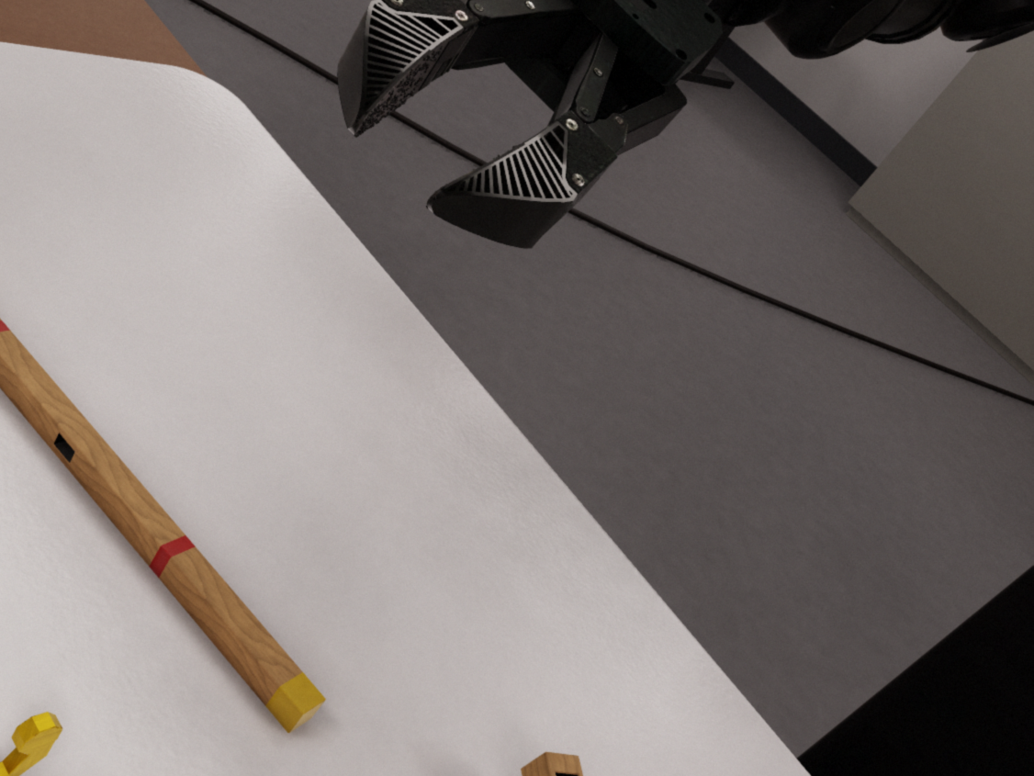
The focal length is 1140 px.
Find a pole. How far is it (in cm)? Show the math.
Pixel: (119, 490)
Edge pixels: (73, 476), (109, 446)
Apparent span = √((109 − 73)² + (476 − 446)²) = 47 px
True span ≈ 1.8 cm
Depth = focal length × true span / apparent span = 1140 × 1.8 / 47 = 43.7 cm
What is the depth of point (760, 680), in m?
1.964
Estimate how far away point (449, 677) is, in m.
0.466
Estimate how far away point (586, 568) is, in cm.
56.8
